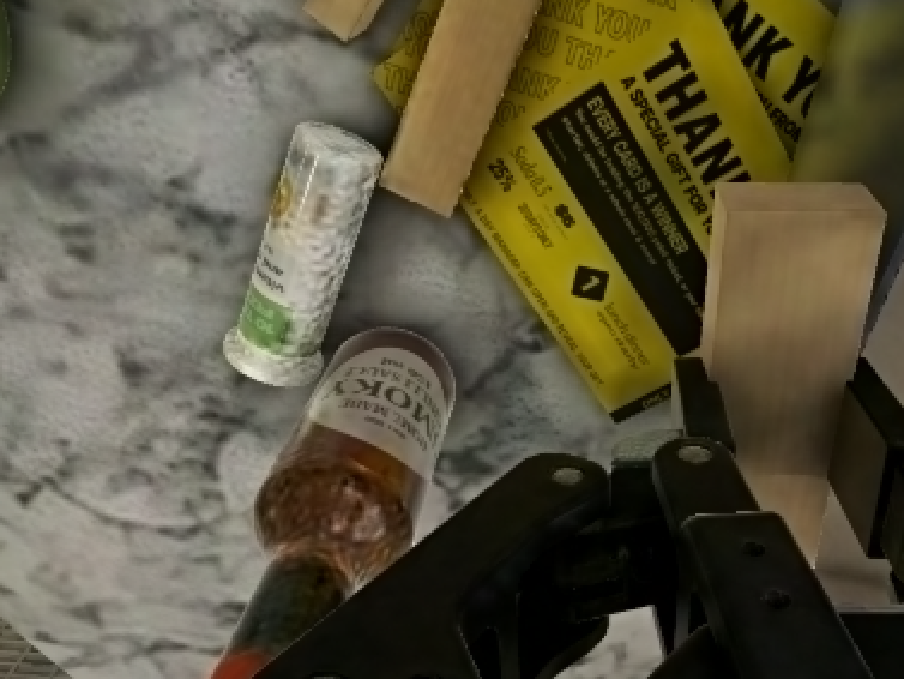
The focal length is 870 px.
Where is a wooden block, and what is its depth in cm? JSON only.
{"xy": [487, 58], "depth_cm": 26.0}
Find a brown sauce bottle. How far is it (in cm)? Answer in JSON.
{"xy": [339, 478], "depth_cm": 25.1}
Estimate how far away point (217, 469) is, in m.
0.372
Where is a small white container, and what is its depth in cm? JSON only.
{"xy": [274, 308], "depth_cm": 29.5}
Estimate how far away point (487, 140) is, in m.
0.288
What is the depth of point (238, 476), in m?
0.374
